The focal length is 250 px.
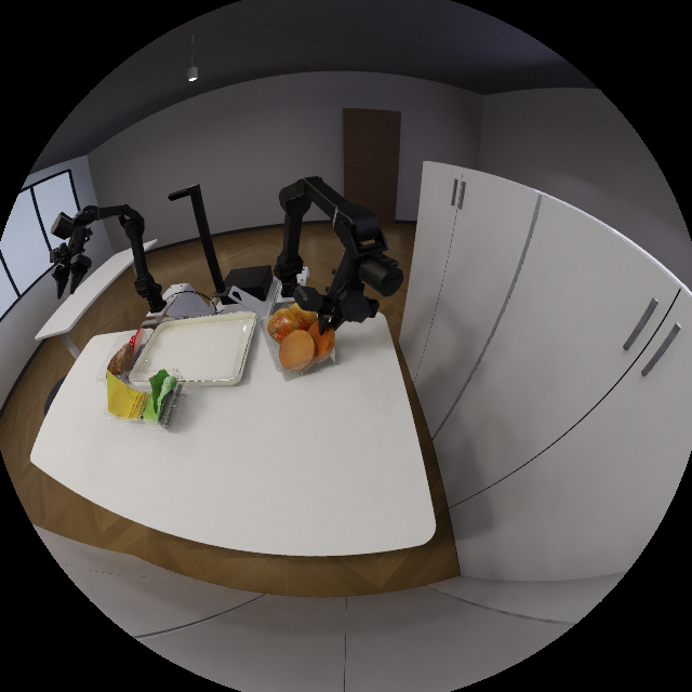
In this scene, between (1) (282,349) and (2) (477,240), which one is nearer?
(1) (282,349)

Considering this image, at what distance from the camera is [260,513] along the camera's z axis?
335mm

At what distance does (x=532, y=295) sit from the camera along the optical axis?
1.644 feet

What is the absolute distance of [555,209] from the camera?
359 mm

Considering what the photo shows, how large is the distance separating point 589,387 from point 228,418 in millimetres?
755

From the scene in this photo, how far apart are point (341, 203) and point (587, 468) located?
745mm

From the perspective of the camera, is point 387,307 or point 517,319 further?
point 387,307

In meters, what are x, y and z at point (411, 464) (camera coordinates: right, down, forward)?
(0.117, 0.212, 0.401)

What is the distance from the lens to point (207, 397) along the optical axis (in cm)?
50.2

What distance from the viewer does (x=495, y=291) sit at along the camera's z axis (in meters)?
0.659

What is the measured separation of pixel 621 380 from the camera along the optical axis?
245 mm

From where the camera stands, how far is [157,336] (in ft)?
2.113

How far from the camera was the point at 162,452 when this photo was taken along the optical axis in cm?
39.3

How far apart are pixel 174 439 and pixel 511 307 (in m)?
0.911

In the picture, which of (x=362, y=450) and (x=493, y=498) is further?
(x=493, y=498)

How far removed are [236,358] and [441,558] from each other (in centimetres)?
121.2

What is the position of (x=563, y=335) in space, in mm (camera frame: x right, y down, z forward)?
(484, -23, 404)
